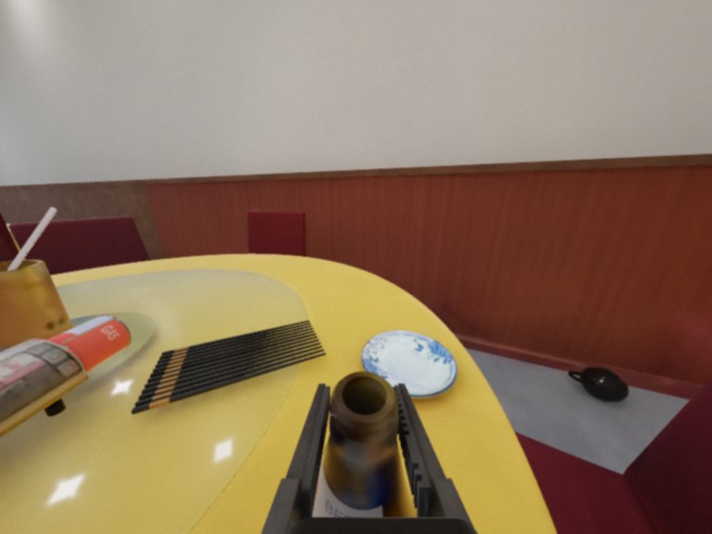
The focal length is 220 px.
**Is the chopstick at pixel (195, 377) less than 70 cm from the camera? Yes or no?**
yes

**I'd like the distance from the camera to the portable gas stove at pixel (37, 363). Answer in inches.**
The camera is 10.5 in from the portable gas stove at pixel (37, 363).

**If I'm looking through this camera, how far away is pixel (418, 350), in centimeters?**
43.5 cm.

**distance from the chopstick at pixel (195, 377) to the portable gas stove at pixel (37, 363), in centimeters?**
About 16.5 cm, straight-line.

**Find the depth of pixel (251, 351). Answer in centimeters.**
40.7 cm.

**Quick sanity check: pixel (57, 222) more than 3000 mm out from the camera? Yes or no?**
no

